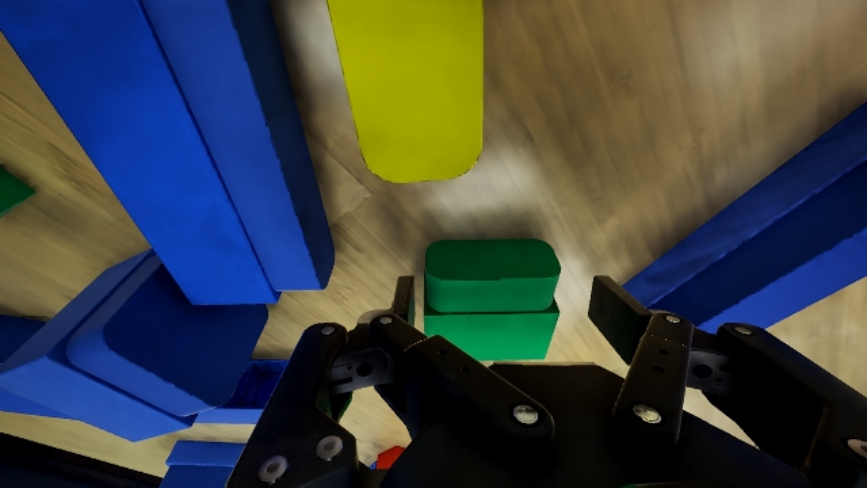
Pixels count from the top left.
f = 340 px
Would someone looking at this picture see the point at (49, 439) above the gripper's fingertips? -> No
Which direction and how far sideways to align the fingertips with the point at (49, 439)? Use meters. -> Left: 0.385 meters
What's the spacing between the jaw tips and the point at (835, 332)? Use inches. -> Around 9.2 inches
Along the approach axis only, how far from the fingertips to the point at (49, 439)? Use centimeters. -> Around 7.5 centimeters
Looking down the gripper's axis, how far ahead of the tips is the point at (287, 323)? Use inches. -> Around 0.9 inches
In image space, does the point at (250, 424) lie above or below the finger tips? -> Below
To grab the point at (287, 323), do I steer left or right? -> Left
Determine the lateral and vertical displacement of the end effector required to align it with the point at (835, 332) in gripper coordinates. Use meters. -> Right: 0.225 meters and down: 0.049 meters
